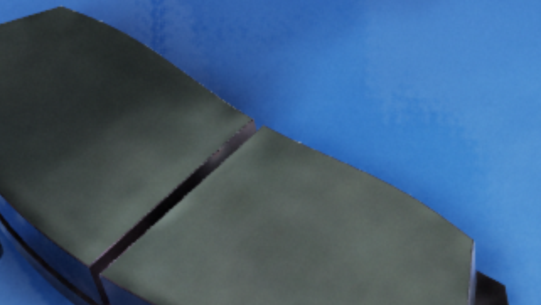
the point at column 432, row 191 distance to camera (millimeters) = 209
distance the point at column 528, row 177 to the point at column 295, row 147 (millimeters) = 36
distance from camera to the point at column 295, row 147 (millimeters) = 199
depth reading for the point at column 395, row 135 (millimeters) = 218
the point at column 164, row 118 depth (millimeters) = 207
